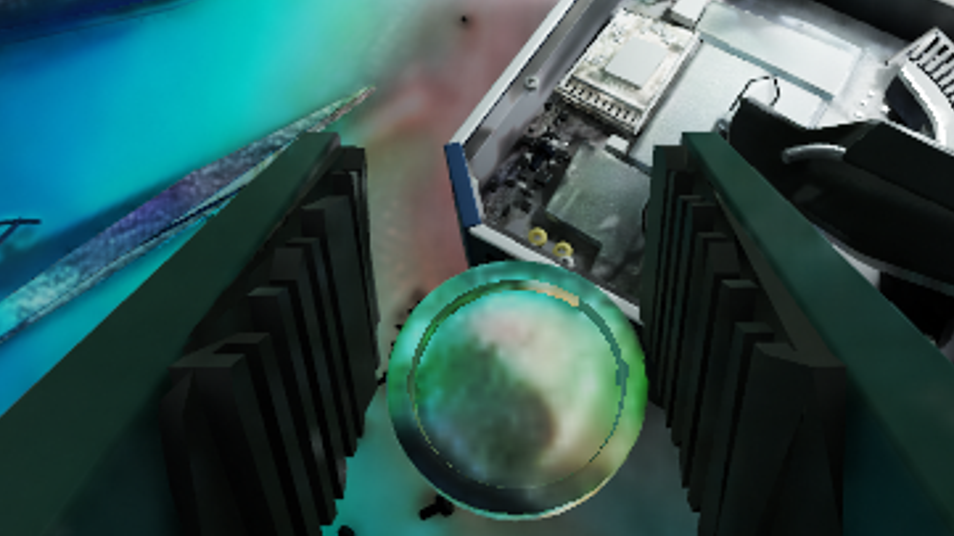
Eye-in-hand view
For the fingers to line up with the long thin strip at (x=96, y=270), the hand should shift 4.4 inches to the left.
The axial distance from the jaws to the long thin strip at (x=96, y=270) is 3.4 inches.
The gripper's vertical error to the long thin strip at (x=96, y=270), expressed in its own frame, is 2.0 inches down.
